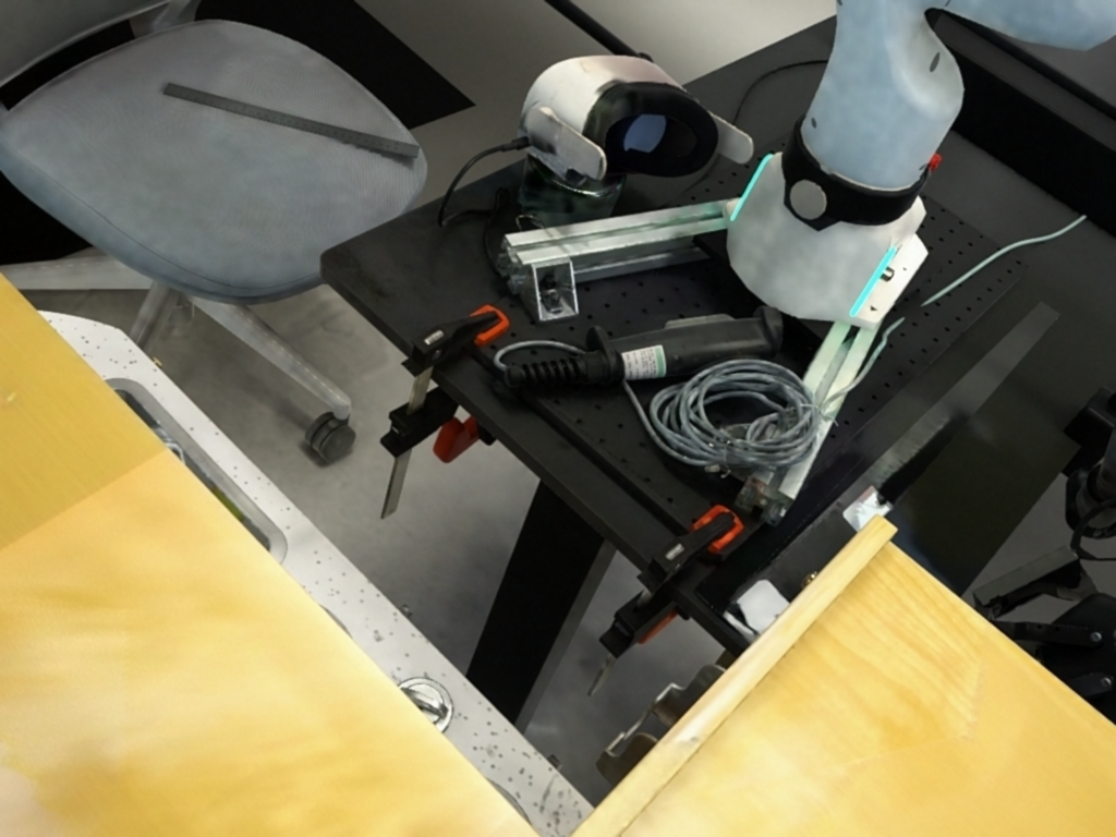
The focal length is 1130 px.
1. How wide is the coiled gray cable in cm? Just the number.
13.8
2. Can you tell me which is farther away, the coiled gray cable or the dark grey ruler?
dark grey ruler
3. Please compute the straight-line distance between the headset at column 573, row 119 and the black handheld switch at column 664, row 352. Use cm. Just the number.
21.4
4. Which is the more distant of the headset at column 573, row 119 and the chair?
chair
